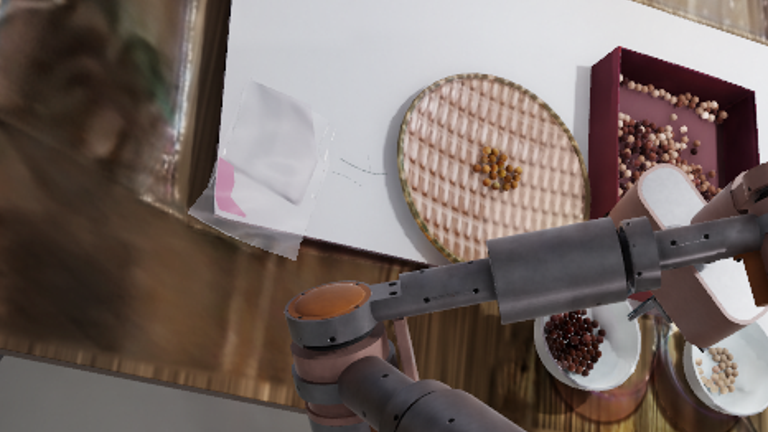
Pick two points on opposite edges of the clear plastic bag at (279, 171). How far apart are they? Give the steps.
Actual span ≈ 9.5 cm
Endpoints: (220, 146), (321, 190)
Apparent span = sqrt((321 - 220)^2 + (190 - 146)^2) = 110 px
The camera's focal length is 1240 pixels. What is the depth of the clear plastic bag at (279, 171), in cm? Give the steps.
Depth = focal length * actual span / apparent span = 1240 * 9.5 / 110 = 107.1 cm
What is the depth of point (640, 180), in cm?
99.7
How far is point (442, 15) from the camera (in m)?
1.233
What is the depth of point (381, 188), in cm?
113.0
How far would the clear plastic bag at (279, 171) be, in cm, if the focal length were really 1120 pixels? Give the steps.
Depth = focal length * actual span / apparent span = 1120 * 9.5 / 110 = 96.7 cm
